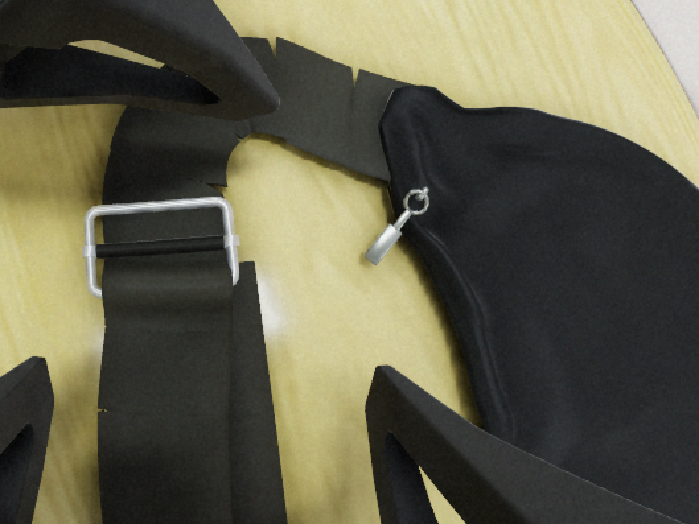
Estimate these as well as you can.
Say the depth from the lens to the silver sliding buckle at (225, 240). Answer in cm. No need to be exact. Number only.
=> 15
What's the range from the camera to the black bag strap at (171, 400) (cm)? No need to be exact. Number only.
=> 14
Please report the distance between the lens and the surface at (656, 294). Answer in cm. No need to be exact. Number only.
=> 19
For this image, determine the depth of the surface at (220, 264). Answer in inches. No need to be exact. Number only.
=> 6
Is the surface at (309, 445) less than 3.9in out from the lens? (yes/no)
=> No
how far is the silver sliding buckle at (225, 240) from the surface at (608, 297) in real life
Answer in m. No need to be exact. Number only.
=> 0.14
